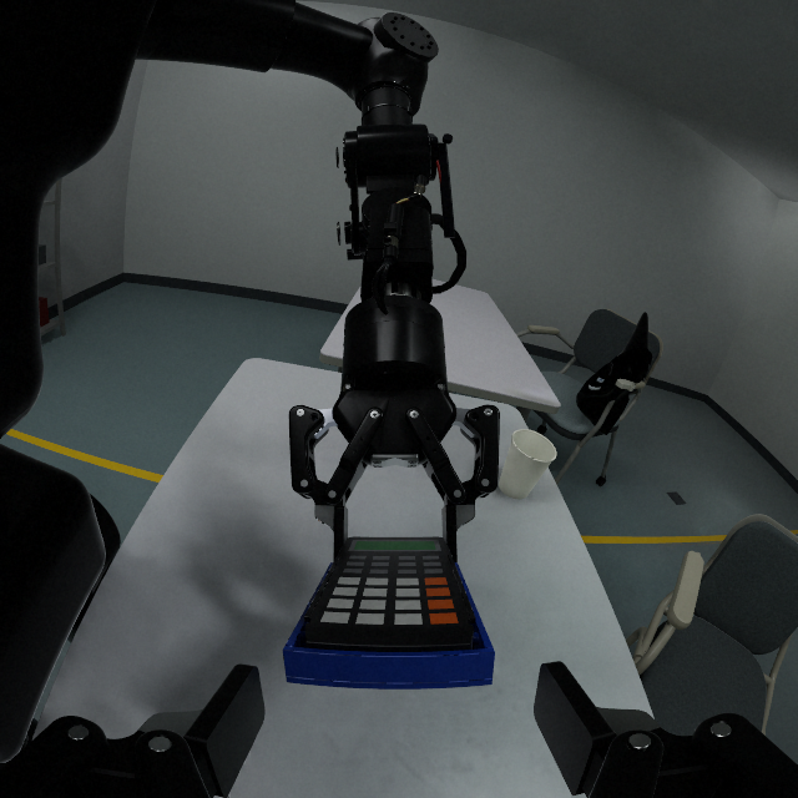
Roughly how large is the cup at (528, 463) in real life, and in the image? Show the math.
Real size: about 10.8 cm
Edge pixels: (519, 499), (537, 432)
Size in the image = sqrt((537 - 519)^2 + (499 - 432)^2) = 69 px
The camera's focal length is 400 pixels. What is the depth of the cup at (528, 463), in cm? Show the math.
Distance = focal length * real size / size in the image = 400 * 10.8 / 69 = 62.6 cm
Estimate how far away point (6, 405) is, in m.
0.158
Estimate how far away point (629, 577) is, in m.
1.422
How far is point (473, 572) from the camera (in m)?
0.446
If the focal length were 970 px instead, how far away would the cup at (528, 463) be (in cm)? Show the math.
Distance = focal length * real size / size in the image = 970 * 10.8 / 69 = 151.8 cm
